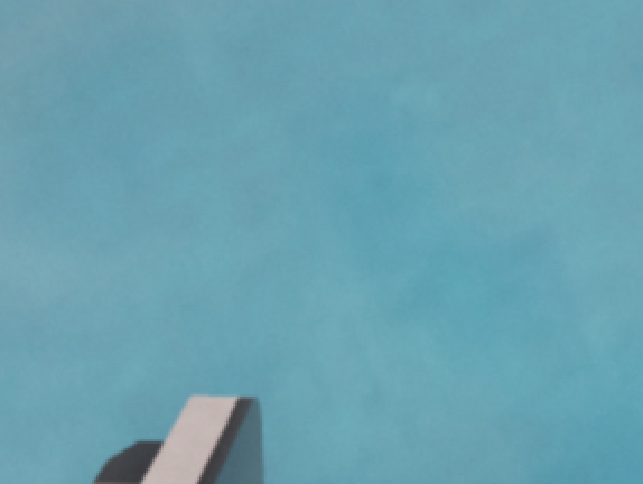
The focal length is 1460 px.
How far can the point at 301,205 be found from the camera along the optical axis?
0.699 ft

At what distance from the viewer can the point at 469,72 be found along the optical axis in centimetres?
21.2

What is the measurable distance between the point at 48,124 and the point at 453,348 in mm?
68

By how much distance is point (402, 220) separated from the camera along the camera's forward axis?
0.211 meters

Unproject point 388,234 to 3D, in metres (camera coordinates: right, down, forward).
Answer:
(0.010, -0.001, 0.212)

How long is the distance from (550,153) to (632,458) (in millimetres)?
46

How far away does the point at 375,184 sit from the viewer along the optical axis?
0.212m

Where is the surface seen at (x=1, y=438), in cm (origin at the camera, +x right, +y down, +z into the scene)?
(-4.6, 2.8, 21.6)

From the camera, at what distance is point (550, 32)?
211 millimetres

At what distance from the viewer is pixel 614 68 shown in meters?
0.210

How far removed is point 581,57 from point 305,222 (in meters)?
0.047

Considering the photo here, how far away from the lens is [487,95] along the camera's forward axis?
21.1cm

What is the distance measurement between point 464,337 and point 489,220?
1.7 centimetres

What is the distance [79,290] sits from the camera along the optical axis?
0.216 meters

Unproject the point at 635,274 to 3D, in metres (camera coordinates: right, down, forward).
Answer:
(0.045, 0.005, 0.208)

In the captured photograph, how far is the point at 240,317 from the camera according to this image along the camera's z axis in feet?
0.699

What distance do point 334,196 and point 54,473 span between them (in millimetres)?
57
